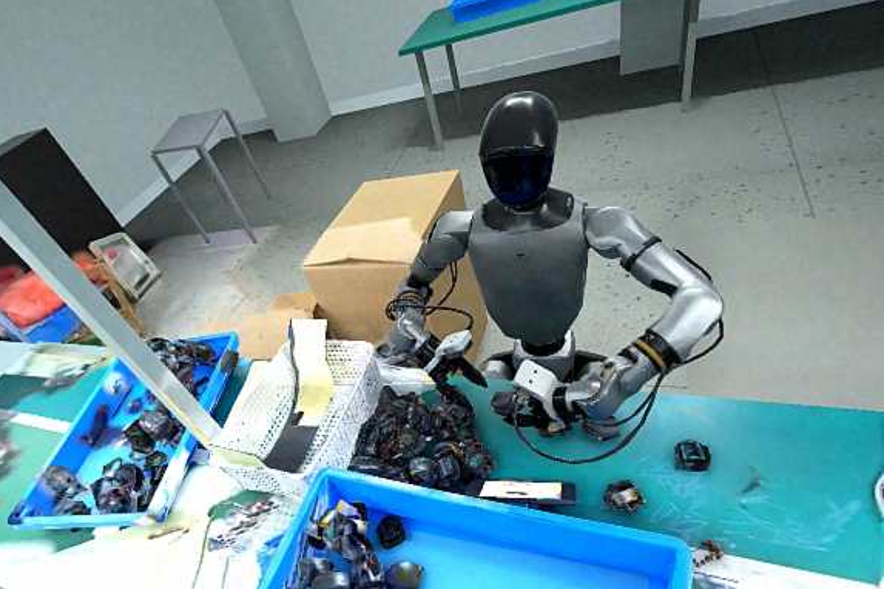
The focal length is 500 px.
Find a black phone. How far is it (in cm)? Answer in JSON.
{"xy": [537, 497], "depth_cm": 80.8}
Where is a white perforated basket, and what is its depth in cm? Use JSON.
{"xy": [264, 481], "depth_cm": 101.9}
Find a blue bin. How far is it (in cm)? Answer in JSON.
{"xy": [113, 400], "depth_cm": 143.7}
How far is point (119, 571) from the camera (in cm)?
103.2
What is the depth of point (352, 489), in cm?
92.9
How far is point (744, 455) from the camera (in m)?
0.82
